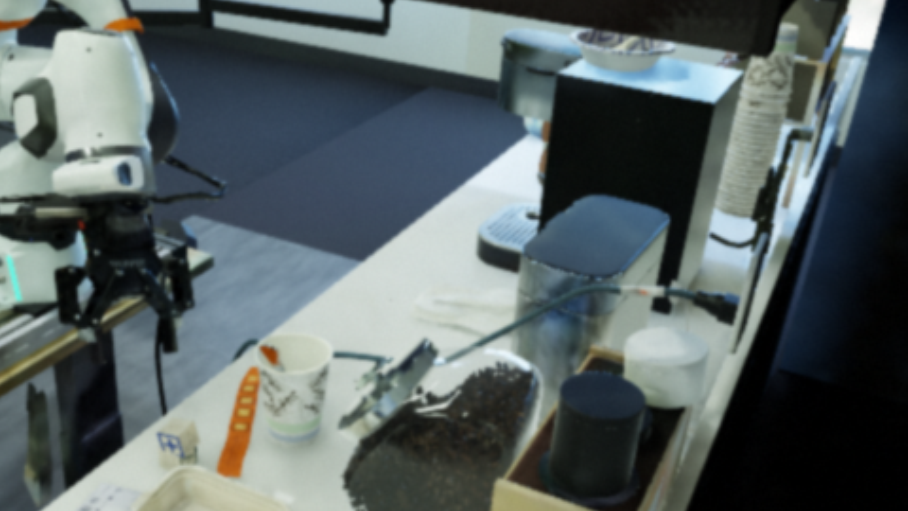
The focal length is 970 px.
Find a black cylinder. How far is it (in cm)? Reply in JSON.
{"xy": [591, 404], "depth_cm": 75.8}
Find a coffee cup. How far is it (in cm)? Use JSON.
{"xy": [288, 400], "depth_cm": 108.8}
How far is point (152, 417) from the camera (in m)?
2.620
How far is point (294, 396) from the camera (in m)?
1.085
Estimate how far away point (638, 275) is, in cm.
117.2
